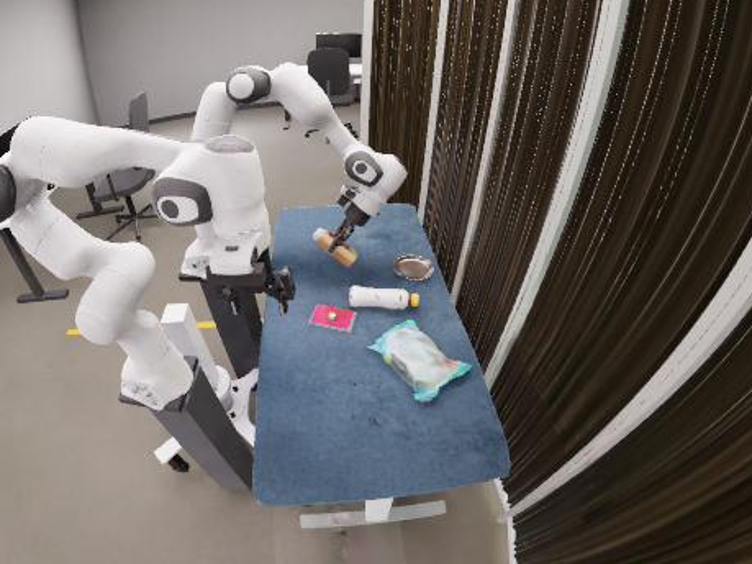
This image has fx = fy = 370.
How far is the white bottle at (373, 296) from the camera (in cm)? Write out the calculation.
Physical size ≈ 18.4 cm
Endpoints: (348, 295), (411, 299)
Size in pixels = √((411 − 348)² + (299 − 295)²) = 63 px
Distance from the camera = focal length × physical size / size in pixels = 370 × 18.4 / 63 = 108.1 cm
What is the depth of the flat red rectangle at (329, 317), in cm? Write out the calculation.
Physical size ≈ 12.6 cm
Endpoints: (312, 314), (353, 322)
Size in pixels = √((353 − 312)² + (322 − 314)²) = 42 px
Distance from the camera = focal length × physical size / size in pixels = 370 × 12.6 / 42 = 111.0 cm
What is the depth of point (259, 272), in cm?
52.6
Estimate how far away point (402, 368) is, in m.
0.953
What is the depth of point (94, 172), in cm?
45.7
